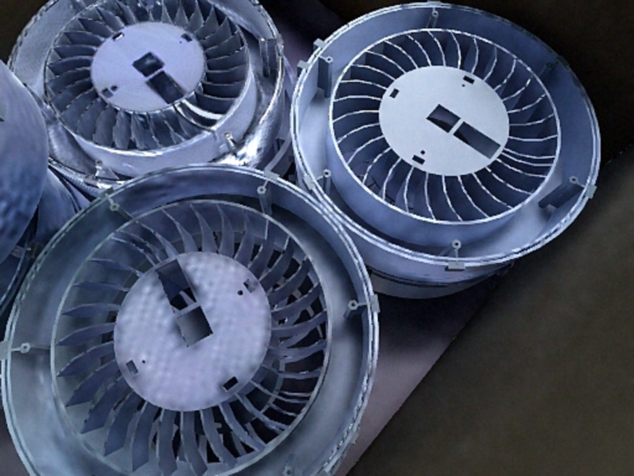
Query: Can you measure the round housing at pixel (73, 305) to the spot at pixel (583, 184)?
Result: It's about 0.250 m.
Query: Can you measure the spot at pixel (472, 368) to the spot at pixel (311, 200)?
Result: It's about 0.107 m.
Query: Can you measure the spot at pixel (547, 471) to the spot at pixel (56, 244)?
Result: It's about 0.202 m.
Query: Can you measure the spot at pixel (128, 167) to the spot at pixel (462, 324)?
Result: It's about 0.228 m.
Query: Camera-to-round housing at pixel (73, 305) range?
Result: It's about 0.185 m away.
